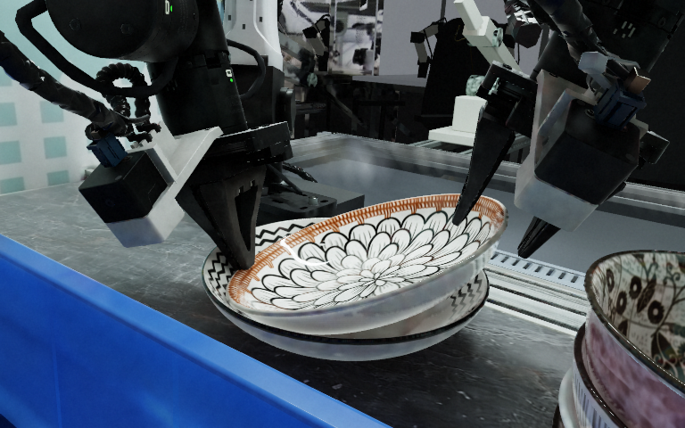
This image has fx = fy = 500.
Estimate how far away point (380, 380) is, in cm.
30.7
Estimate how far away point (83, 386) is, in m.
0.193
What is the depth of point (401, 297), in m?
0.264
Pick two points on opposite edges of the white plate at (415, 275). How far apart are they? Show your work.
Physical size ≈ 17.2 cm
Edge pixels: (233, 306), (505, 229)
Size in pixels = sqrt((505 - 233)^2 + (306 - 229)^2) = 283 px
